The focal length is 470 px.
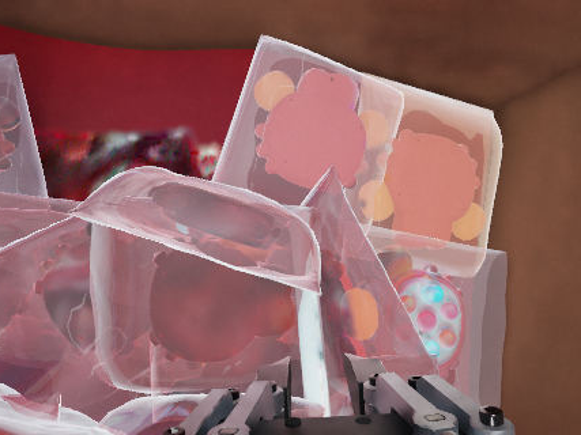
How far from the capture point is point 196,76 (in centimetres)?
41.4

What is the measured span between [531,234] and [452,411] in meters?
0.279

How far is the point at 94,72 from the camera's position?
444mm

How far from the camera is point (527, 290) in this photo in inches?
13.88

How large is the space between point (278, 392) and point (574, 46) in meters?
0.321

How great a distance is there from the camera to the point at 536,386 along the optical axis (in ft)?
1.059

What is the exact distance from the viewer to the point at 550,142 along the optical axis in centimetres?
36.4

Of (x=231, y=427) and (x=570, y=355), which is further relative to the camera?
(x=570, y=355)

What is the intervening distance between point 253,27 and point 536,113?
244 millimetres

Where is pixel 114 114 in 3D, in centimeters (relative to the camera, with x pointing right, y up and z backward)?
(-16.2, 9.5, -43.4)

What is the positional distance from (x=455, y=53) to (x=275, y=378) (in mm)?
297

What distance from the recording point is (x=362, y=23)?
0.346m

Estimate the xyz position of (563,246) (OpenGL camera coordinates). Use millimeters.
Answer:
(193, -21, -327)

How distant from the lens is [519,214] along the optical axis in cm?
38.1

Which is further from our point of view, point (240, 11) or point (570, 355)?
point (240, 11)

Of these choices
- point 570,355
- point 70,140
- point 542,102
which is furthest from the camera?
point 70,140

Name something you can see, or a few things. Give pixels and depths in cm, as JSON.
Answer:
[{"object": "bagged crab toy", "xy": [430, 133], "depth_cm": 37.5}, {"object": "white tube", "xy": [308, 322], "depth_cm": 30.1}]

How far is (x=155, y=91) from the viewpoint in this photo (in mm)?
427
